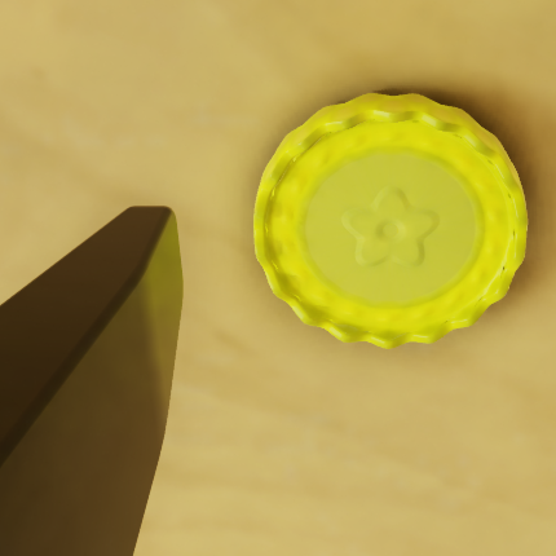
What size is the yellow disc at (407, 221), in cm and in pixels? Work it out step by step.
Physical size ≈ 3.1 cm
Edges: (253, 221), (527, 221)
Apparent size = 527 - 253 = 274 px
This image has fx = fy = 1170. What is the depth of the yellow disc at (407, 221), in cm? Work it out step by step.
Depth = focal length * physical size / apparent size = 1170 * 3.1 / 274 = 13.2 cm
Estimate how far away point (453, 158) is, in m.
0.132
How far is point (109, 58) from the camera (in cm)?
13.2
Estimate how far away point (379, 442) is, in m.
0.158
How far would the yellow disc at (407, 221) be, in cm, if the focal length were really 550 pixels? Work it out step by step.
Depth = focal length * physical size / apparent size = 550 * 3.1 / 274 = 6.2 cm
